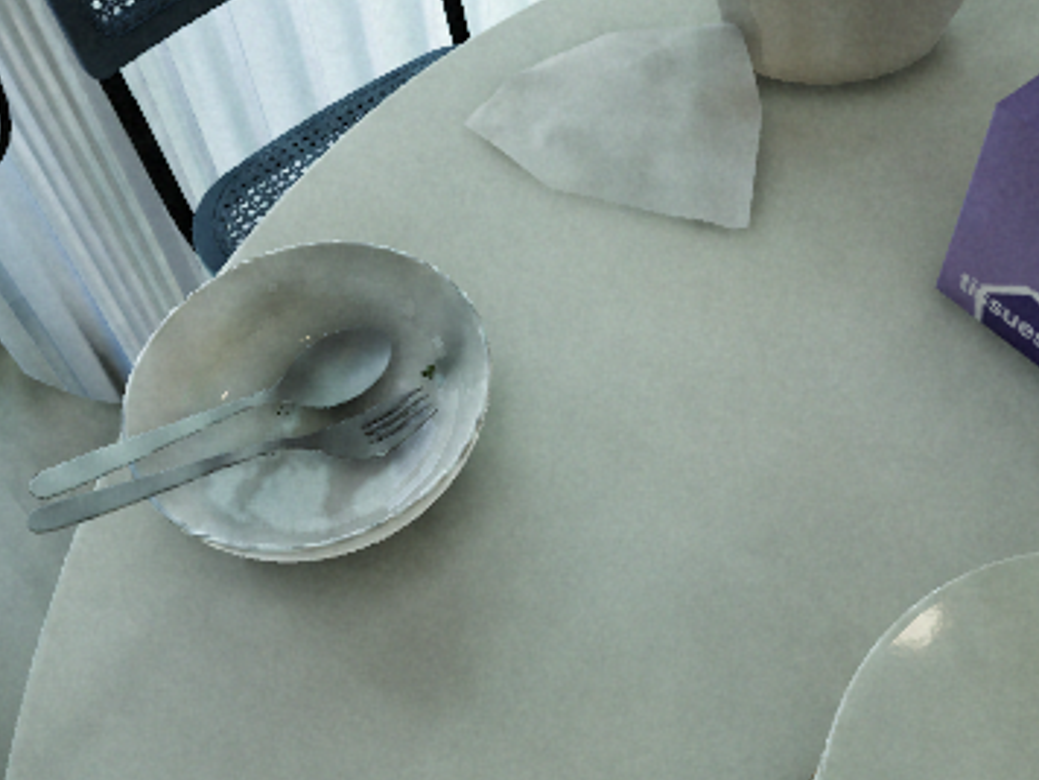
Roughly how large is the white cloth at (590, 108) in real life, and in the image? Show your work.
Real size ~ 17.2 cm
Edges: (493, 96), (758, 129)
Size in the image = sqrt((758 - 493)**2 + (129 - 96)**2) = 267 px
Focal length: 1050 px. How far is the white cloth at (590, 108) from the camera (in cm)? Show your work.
Distance from the camera = focal length * real size / size in the image = 1050 * 17.2 / 267 = 67.6 cm
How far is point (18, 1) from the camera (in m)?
1.128
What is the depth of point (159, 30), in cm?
102.8
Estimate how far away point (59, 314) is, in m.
1.390
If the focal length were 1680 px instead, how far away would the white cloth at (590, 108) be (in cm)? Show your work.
Distance from the camera = focal length * real size / size in the image = 1680 * 17.2 / 267 = 108.2 cm
